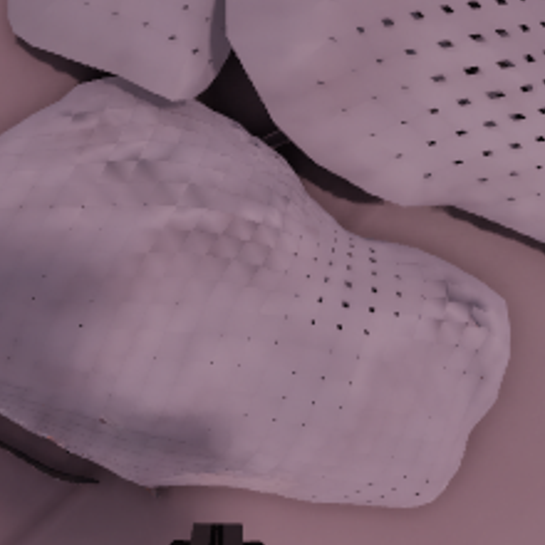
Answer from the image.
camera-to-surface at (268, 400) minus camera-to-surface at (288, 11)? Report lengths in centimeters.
5.2cm
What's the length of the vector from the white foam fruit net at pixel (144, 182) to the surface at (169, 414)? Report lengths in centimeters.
9.5cm
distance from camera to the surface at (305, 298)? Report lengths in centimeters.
21.3cm
